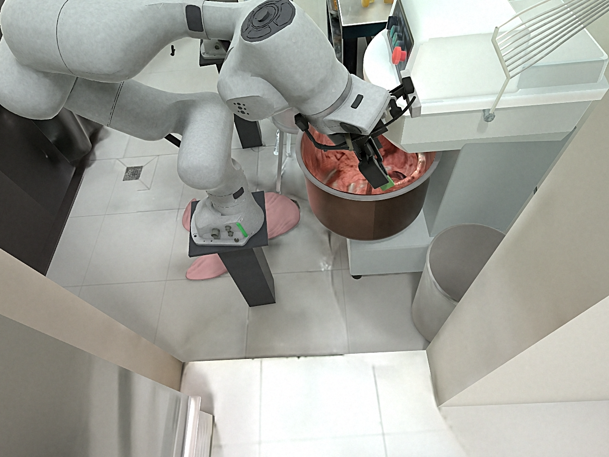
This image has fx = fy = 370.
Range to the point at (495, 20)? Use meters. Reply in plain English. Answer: I'd estimate 0.78 m.
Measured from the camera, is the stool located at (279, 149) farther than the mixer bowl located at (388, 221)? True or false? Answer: true
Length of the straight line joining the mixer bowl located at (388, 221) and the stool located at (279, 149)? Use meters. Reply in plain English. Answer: The distance is about 0.69 m.
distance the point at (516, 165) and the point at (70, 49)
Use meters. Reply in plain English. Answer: ~1.09 m
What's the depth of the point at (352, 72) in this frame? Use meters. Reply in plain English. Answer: The point at (352, 72) sits about 1.37 m away.
